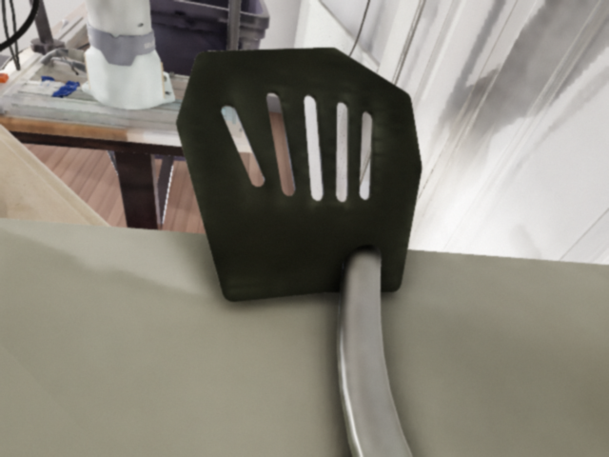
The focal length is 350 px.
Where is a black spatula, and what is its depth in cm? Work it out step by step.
Pixel: (364, 243)
Opposite edges: (210, 252), (407, 252)
Span in the image = 407 − 210 = 197 px
Real span ≈ 7.2 cm
Distance = focal length × real span ÷ span in the image = 350 × 7.2 ÷ 197 = 12.8 cm
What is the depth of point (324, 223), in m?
0.122
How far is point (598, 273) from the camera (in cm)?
17.0
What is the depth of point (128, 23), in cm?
64.1
